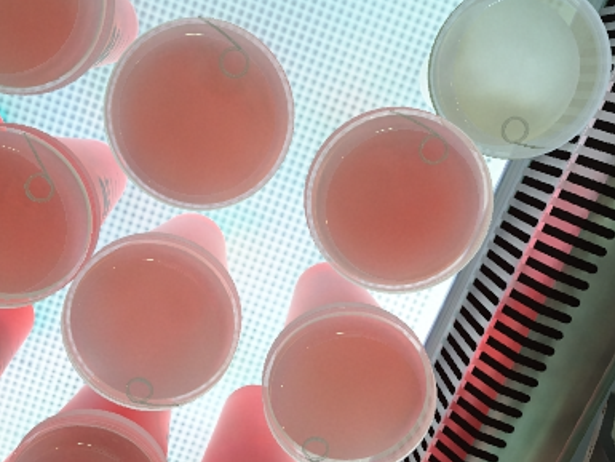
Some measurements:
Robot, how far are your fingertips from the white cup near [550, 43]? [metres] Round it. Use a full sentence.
The white cup near [550, 43] lies roughly 0.28 m from the fingertips.
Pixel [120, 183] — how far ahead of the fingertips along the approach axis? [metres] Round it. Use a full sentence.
The along-axis distance from the fingertips to pixel [120, 183] works out to 0.32 m.
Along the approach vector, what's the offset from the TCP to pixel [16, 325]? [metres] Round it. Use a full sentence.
Projected onto the approach axis, the distance from the fingertips to pixel [16, 325] comes to 0.28 m.
